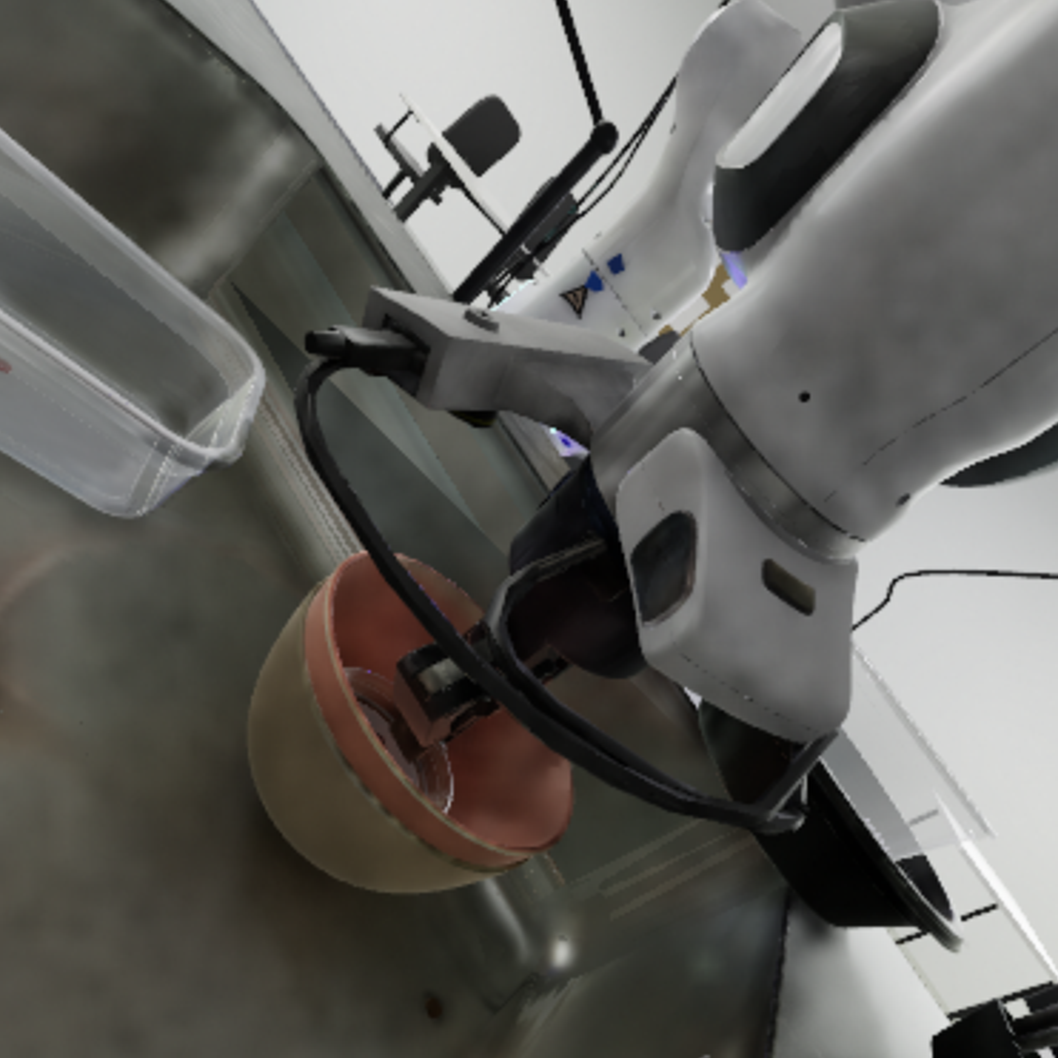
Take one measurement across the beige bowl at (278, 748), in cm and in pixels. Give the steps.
Actual size ≈ 11.3 cm
Edges: (268, 653), (438, 889)
Size in the image = √((438 - 268)² + (889 - 653)²) = 291 px
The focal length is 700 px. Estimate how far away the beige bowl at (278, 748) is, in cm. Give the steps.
Distance = focal length × actual size / size in the image = 700 × 11.3 / 291 = 27.2 cm
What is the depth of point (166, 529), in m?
0.355
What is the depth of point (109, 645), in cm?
28.8
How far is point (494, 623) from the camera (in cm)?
17.8
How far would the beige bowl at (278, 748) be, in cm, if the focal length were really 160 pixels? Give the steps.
Distance = focal length × actual size / size in the image = 160 × 11.3 / 291 = 6.2 cm
